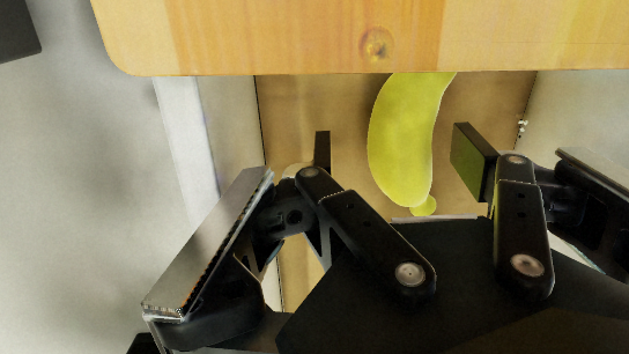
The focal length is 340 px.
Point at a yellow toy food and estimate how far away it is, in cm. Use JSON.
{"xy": [390, 168], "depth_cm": 16.1}
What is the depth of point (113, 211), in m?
0.796
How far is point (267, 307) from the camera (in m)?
0.083
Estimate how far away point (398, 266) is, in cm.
7.7
